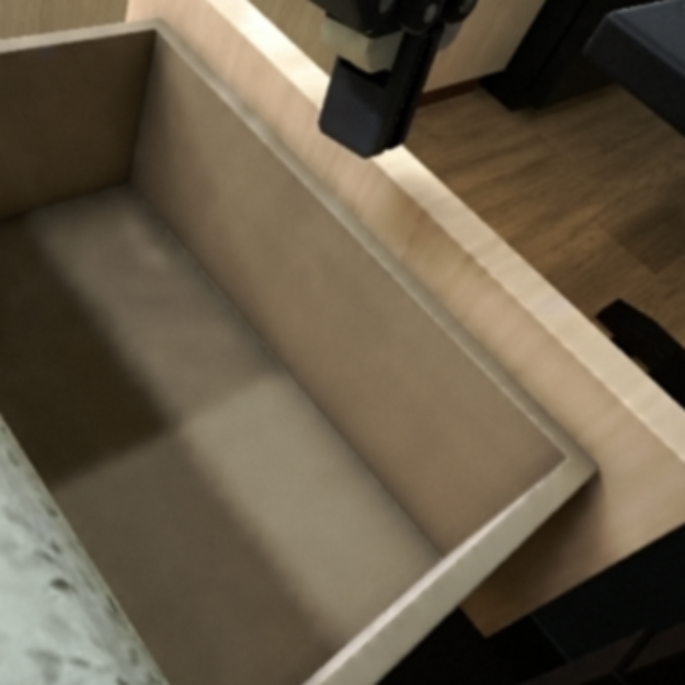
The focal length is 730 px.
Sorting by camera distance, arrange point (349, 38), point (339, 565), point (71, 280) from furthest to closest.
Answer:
point (71, 280) → point (339, 565) → point (349, 38)

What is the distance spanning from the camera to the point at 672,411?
0.761 feet

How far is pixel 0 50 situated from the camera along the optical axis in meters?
0.258

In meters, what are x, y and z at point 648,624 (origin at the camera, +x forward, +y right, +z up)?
(0.941, 0.363, -0.337)

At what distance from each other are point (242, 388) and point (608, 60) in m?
0.238

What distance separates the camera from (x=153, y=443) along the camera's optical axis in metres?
0.285

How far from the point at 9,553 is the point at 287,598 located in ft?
0.600

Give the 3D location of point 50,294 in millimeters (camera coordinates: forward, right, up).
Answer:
(308, -128, 21)

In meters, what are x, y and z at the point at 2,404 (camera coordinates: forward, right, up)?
(0.271, -0.131, -0.024)

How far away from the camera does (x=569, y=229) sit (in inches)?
70.54

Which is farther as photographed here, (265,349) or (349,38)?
(265,349)

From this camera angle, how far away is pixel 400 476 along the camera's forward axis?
0.988 feet

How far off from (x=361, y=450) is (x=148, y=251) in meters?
0.137

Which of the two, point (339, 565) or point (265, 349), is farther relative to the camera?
point (265, 349)

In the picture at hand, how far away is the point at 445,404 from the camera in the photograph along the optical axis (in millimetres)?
268

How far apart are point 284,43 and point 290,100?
0.027 metres

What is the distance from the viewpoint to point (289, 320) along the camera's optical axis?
12.35 inches

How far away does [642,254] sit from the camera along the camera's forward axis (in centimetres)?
183.4

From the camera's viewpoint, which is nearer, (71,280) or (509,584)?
(509,584)

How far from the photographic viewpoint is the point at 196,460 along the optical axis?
0.288m

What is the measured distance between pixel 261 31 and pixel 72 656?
0.248 m

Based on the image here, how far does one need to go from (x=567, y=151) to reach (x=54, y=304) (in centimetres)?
192.1

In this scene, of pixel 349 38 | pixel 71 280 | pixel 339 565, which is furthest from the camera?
pixel 71 280
